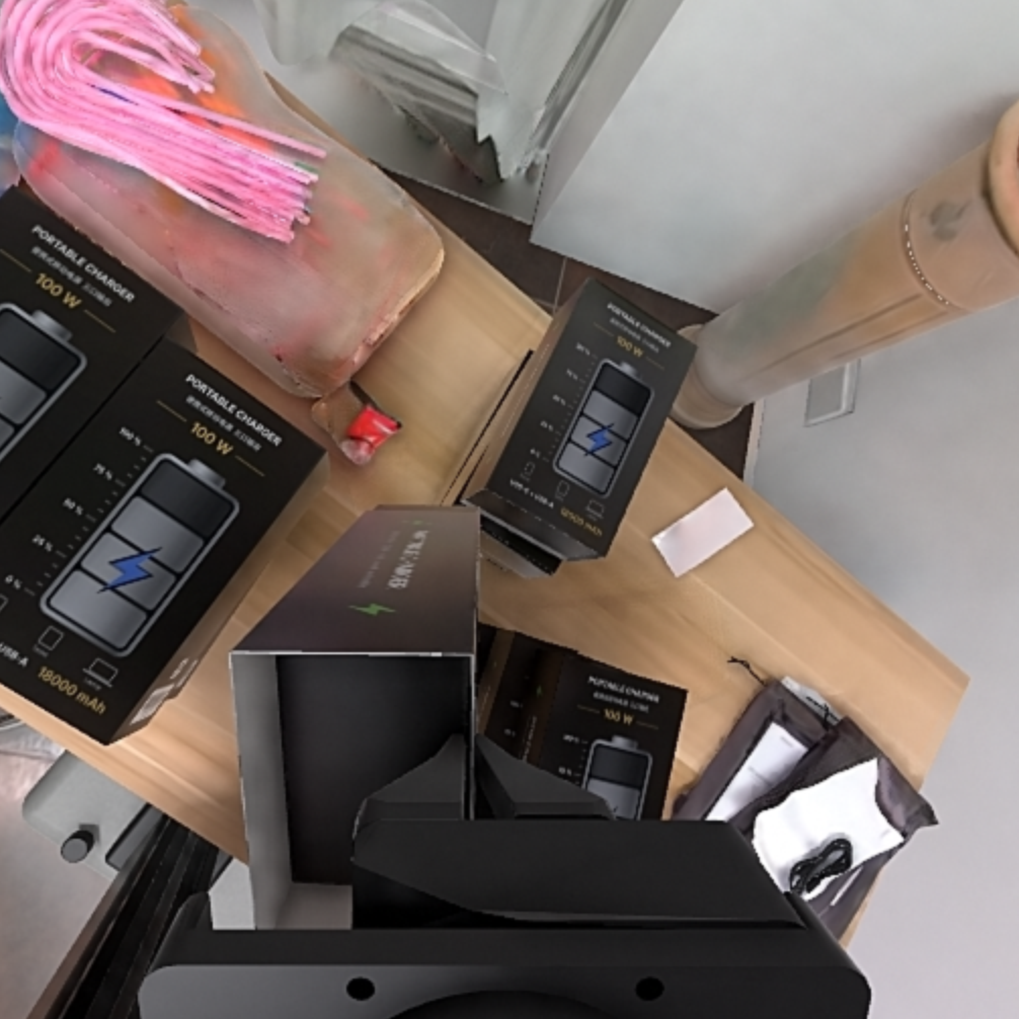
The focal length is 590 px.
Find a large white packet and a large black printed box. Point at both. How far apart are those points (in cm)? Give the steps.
Large white packet: pixel (815, 825), depth ≈ 59.6 cm
Large black printed box: pixel (61, 629), depth ≈ 28.0 cm
Gap in the image plane ≈ 60.8 cm
Depth gap = 59.6 - 28.0 = 31.6 cm
Distance = √(gap in the image plane² + depth gap²) = √(60.8² + 31.6²) = 68.5 cm
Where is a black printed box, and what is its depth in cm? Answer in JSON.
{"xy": [412, 586], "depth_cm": 19.6}
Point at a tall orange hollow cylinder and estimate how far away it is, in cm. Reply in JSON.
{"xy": [906, 272], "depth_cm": 90.9}
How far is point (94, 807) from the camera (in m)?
0.957
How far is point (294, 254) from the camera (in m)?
0.530
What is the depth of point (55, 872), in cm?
110.2
